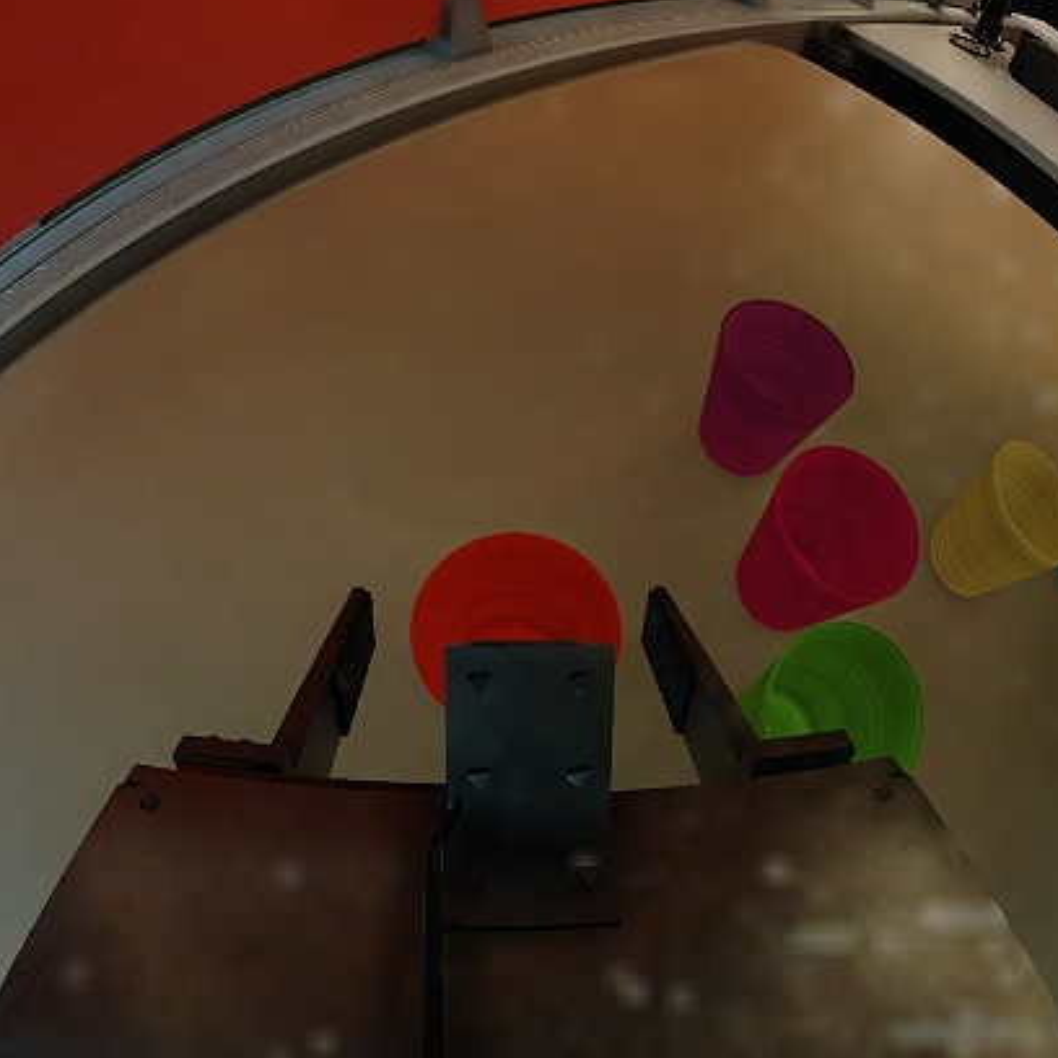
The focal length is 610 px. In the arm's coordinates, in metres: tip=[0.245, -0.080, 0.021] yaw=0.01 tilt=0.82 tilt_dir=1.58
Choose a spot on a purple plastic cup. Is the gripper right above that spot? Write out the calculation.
Purple plastic cup: at (784, 343)
Going straight down, the gripper lands at: (505, 669)
Error right in the image ≈ 0.159 m
Error up in the image ≈ 0.163 m
Image right, in the arm's axes = (cos(yaw), sin(yaw)) = (cos(0.01), sin(0.01)) = (1.000, 0.010)
Image up, in the arm's axes = (-sin(yaw), cos(yaw)) = (-0.010, 1.000)
Move = error right · image right + error up · image up = 0.159 · (1.000, 0.010) + 0.163 · (-0.010, 1.000) = (0.157, 0.165) m
Target = tip + move = (0.245, -0.080) + (0.157, 0.165) = (0.402, 0.085) m
Distance to move = √(0.157² + 0.165²) = 0.228 m
Lined up (within 0.02 m)? 0.228 ≥ 0.02, so no
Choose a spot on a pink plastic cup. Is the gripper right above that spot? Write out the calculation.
Pink plastic cup: at (867, 532)
Going straight down, the gripper lands at: (505, 669)
Error right in the image ≈ 0.181 m
Error up in the image ≈ 0.049 m
Image right, in the arm's axes = (cos(yaw), sin(yaw)) = (cos(0.01), sin(0.01)) = (1.000, 0.010)
Image up, in the arm's axes = (-sin(yaw), cos(yaw)) = (-0.010, 1.000)
Move = error right · image right + error up · image up = 0.181 · (1.000, 0.010) + 0.049 · (-0.010, 1.000) = (0.181, 0.051) m
Target = tip + move = (0.245, -0.080) + (0.181, 0.051) = (0.426, -0.029) m
Distance to move = √(0.181² + 0.051²) = 0.188 m
Lined up (within 0.02 m)? 0.188 ≥ 0.02, so no
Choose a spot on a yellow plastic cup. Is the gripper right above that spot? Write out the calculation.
Yellow plastic cup: at (1015, 540)
Going straight down, the gripper lands at: (505, 669)
Error right in the image ≈ 0.263 m
Error up in the image ≈ 0.032 m
Image right, in the arm's axes = (cos(yaw), sin(yaw)) = (cos(0.01), sin(0.01)) = (1.000, 0.010)
Image up, in the arm's axes = (-sin(yaw), cos(yaw)) = (-0.010, 1.000)
Move = error right · image right + error up · image up = 0.263 · (1.000, 0.010) + 0.032 · (-0.010, 1.000) = (0.263, 0.035) m
Target = tip + move = (0.245, -0.080) + (0.263, 0.035) = (0.508, -0.045) m
Distance to move = √(0.263² + 0.035²) = 0.265 m
Lined up (within 0.02 m)? 0.265 ≥ 0.02, so no
